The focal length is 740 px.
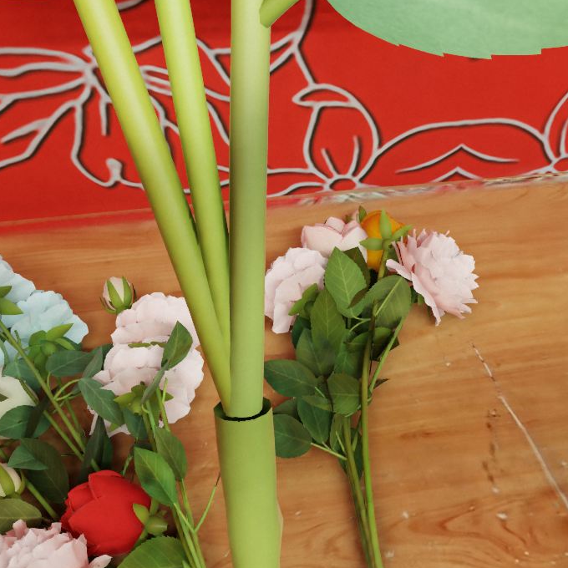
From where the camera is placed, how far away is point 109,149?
0.662m

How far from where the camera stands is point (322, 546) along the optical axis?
465 mm

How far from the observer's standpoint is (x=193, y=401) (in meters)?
0.549

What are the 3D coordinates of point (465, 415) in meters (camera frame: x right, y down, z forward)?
(0.132, 0.096, 0.528)

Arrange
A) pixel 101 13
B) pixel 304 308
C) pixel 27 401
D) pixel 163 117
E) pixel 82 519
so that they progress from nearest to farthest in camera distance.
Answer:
1. pixel 101 13
2. pixel 82 519
3. pixel 27 401
4. pixel 304 308
5. pixel 163 117

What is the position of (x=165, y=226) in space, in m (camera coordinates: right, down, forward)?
(-0.010, -0.005, 0.065)

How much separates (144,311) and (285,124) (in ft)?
0.777

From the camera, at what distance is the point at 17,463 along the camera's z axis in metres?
0.484

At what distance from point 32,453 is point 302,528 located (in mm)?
184

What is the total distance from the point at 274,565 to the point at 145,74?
1.934 feet

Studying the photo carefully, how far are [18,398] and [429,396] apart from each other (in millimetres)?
293

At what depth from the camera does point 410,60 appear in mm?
633

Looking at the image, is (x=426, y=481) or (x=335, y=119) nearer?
(x=426, y=481)

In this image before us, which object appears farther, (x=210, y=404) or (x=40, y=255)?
(x=40, y=255)

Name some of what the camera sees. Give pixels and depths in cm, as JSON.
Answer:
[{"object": "pale pink flower", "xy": [41, 564], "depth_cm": 39.8}, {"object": "scarlet rose", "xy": [114, 504], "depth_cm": 44.6}, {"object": "light blue flower", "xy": [24, 319], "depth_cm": 53.7}]

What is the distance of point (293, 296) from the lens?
0.568 meters

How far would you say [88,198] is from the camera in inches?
27.36

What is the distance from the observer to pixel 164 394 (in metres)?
0.499
